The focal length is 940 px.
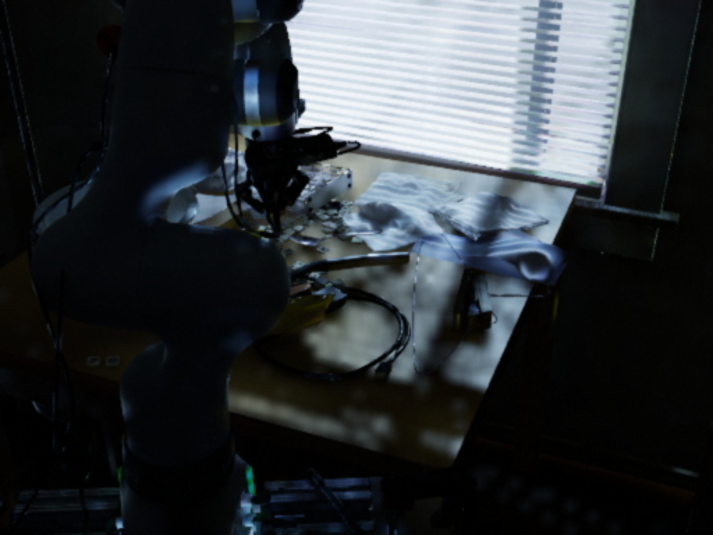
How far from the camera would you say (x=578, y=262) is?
2.087m

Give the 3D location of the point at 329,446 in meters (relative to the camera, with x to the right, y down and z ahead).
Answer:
(-0.037, 0.247, 1.299)

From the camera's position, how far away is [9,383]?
60.21 inches

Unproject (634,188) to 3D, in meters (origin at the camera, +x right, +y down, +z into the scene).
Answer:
(0.571, -0.162, 1.935)

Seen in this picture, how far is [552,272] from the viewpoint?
1633mm

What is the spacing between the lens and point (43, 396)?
1.511 meters

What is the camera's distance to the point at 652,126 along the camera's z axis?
1.859 m

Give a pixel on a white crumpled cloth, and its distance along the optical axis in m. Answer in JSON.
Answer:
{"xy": [389, 216], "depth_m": 1.811}

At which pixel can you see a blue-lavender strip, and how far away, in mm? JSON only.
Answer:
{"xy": [524, 251], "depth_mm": 1662}

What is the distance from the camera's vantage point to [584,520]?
84.91 inches

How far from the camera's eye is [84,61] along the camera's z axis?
91.93 inches

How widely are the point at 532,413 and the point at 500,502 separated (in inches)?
8.80

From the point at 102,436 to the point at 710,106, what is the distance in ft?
5.382

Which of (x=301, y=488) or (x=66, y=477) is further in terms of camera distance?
(x=66, y=477)

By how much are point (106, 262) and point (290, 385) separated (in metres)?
0.570

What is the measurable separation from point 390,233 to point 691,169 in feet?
2.077

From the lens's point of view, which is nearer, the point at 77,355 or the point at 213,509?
the point at 213,509

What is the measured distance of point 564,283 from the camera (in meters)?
2.126

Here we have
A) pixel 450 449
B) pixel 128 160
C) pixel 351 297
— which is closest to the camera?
pixel 128 160
